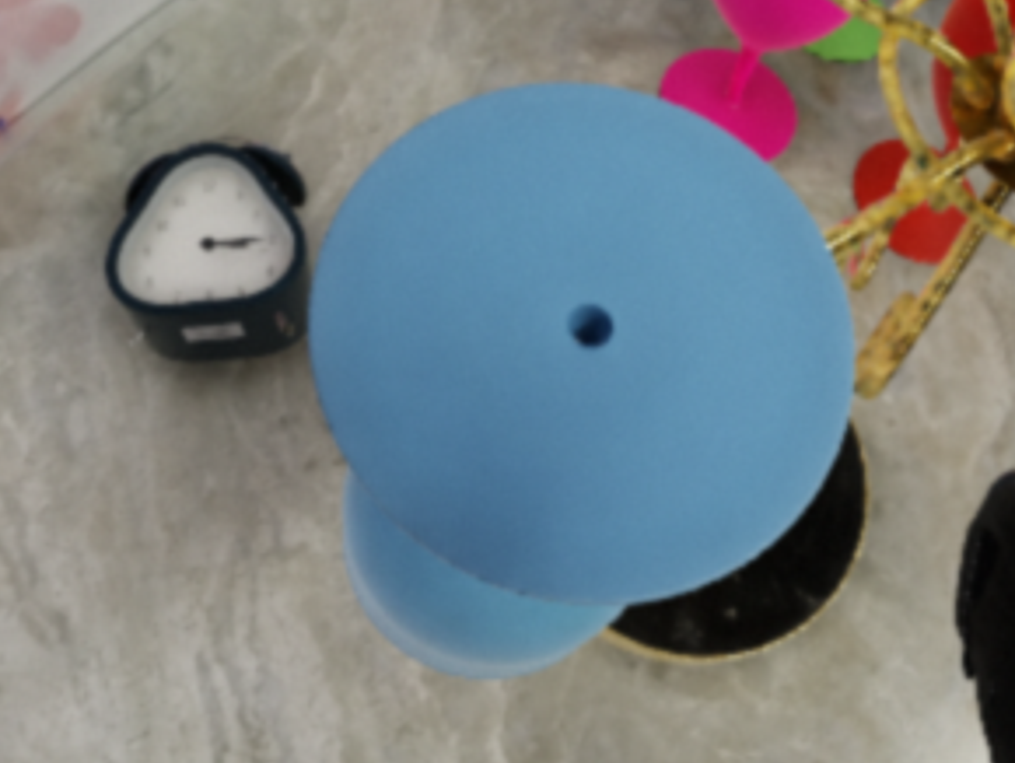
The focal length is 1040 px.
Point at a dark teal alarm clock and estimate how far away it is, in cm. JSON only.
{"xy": [229, 229], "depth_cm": 43.8}
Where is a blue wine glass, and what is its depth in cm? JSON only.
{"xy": [491, 337], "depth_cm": 13.6}
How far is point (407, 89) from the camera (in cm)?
51.7
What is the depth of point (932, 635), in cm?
41.5
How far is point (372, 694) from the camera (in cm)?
41.6
